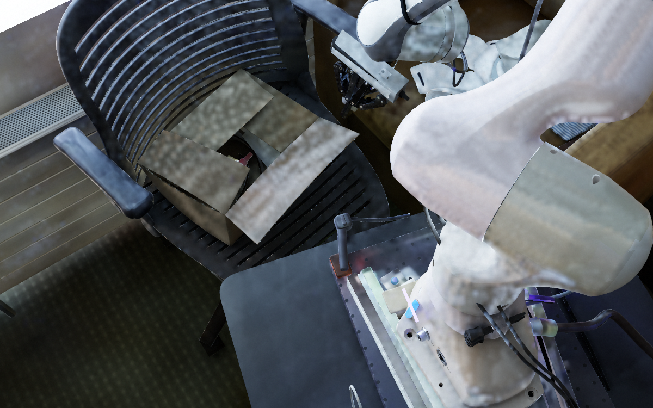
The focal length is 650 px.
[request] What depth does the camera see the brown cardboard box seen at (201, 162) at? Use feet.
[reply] Around 4.1 ft.
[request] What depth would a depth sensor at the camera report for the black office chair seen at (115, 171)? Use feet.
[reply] About 3.7 ft.
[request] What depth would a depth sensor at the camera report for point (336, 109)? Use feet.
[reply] Approximately 5.7 ft.
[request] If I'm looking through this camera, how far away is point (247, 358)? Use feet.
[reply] Somewhere near 3.1 ft.
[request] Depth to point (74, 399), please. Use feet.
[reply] The depth is 5.4 ft.
